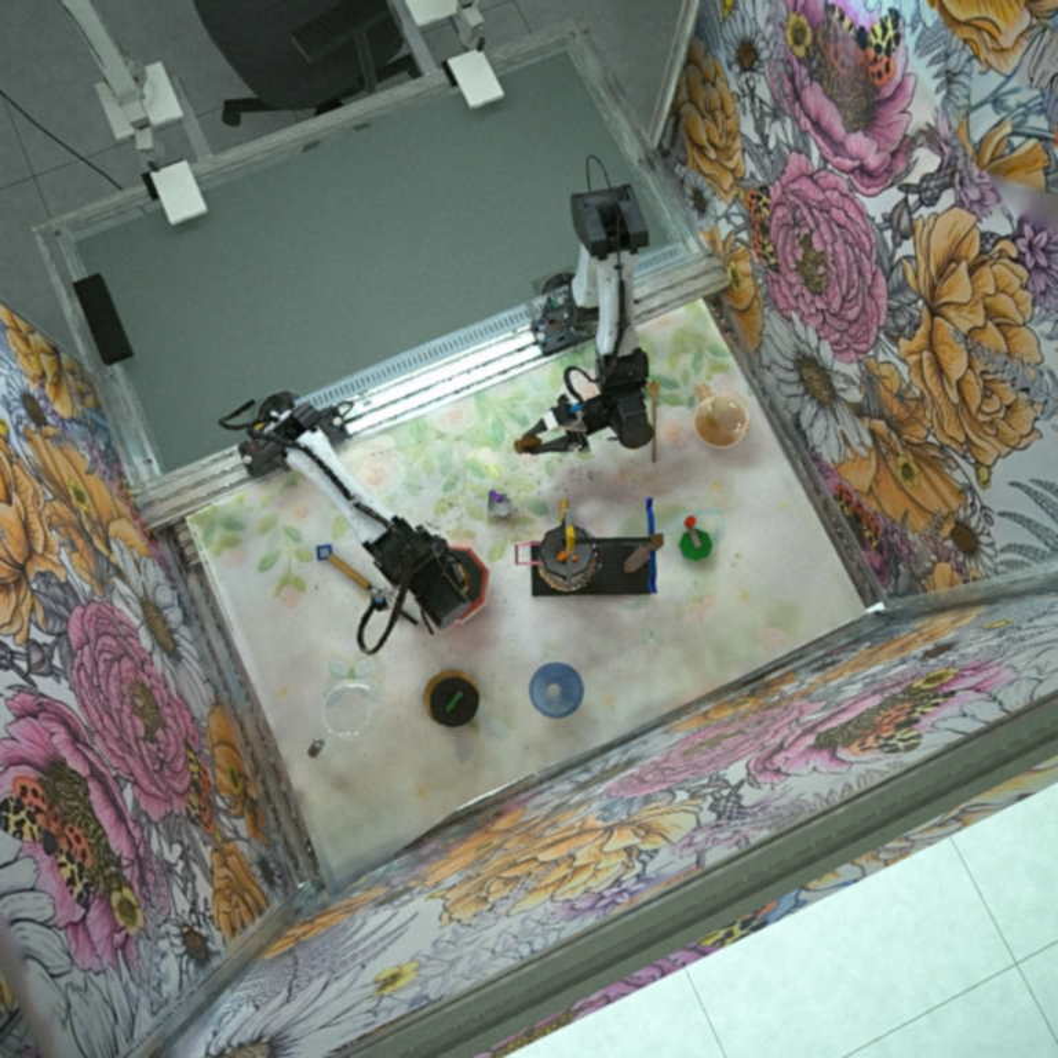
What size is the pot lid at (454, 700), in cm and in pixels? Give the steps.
Actual size: about 8.8 cm
Edges: (454, 676), (454, 727)
Size in the image = 727 - 676 = 51 px
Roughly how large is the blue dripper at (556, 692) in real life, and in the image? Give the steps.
Actual size: about 9.6 cm
Edges: (556, 662), (556, 718)
Size in the image = 718 - 662 = 56 px
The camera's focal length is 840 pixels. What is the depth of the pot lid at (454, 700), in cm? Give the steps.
Distance = focal length * actual size / size in the image = 840 * 8.8 / 51 = 144.9 cm
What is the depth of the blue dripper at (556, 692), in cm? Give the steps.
Distance = focal length * actual size / size in the image = 840 * 9.6 / 56 = 144.0 cm
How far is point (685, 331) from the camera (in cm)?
168.4
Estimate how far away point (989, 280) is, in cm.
103.4
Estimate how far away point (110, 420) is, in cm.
161.3
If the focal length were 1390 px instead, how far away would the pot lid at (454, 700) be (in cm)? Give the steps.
Distance = focal length * actual size / size in the image = 1390 * 8.8 / 51 = 239.8 cm
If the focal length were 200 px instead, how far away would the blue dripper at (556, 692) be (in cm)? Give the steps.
Distance = focal length * actual size / size in the image = 200 * 9.6 / 56 = 34.3 cm
